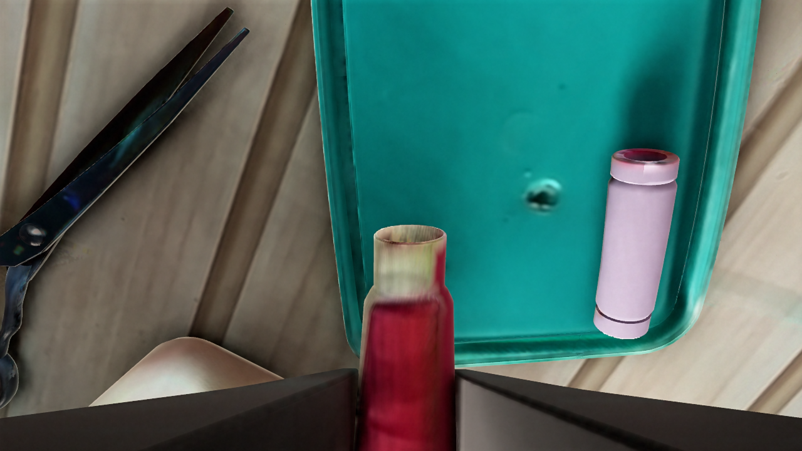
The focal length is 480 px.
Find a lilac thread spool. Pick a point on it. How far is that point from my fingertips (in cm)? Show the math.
Where the fingertips would meet: pixel (404, 413), depth ≈ 7.2 cm
Lilac thread spool: pixel (633, 246), depth ≈ 10.7 cm
Ahead = object depth − fingertip depth = 10.7 − 7.2 = 3.5 cm
Right of the fingertips ≈ 5.1 cm
Down from the fingertips ≈ -2.3 cm
Total distance = √(ahead² + right² + down²) = √(3.5² + 5.1² + (-2.3)²) = 6.6 cm
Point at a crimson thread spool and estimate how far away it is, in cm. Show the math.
Location: (389, 379)
Opposite edges: (361, 337), (454, 337)
Span in pixels = 454 − 361 = 93 px
Actual span ≈ 1.1 cm
Distance = focal length × actual span ÷ span in pixels = 480 × 1.1 ÷ 93 = 5.7 cm
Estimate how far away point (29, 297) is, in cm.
14.2
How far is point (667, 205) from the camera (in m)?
0.104
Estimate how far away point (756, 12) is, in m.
0.100
